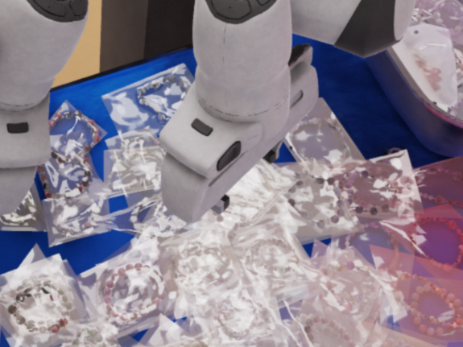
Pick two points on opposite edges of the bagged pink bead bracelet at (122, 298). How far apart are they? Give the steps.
Real size: about 8.8 cm
Opposite edges: (92, 312), (172, 275)
Apparent size = sqrt((172 - 92)^2 + (312 - 275)^2) = 88 px
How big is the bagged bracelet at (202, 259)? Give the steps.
Real size: about 6.1 cm
Opposite edges: (178, 271), (231, 246)
Apparent size = sqrt((231 - 178)^2 + (271 - 246)^2) = 59 px
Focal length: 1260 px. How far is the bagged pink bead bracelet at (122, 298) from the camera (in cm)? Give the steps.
Distance = focal length * real size / apparent size = 1260 * 8.8 / 88 = 126.0 cm
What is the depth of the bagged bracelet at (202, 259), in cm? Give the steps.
Distance = focal length * real size / apparent size = 1260 * 6.1 / 59 = 130.3 cm
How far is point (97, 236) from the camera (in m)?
1.32
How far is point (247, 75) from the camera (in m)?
1.09
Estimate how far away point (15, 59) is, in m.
1.11
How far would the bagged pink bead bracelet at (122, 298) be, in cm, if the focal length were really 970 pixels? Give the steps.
Distance = focal length * real size / apparent size = 970 * 8.8 / 88 = 97.0 cm
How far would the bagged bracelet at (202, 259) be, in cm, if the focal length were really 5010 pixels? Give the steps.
Distance = focal length * real size / apparent size = 5010 * 6.1 / 59 = 518.0 cm
